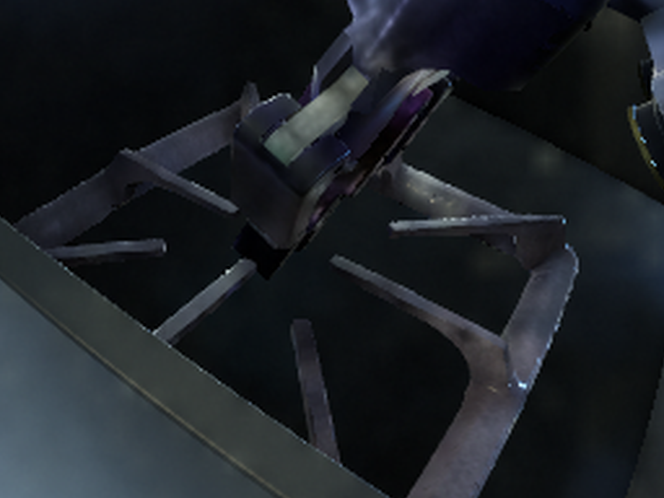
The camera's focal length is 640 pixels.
Comparing the burner grate located at (520, 237) and the spot at (136, 128), the more distant object is the spot at (136, 128).
Straight-line distance, the burner grate located at (520, 237) to the spot at (496, 22): 180 mm.
Measured from the camera, the spot at (592, 35) is 661 mm away.
The Euclidean distance from the spot at (136, 128) to the spot at (522, 333) measures 366 mm.
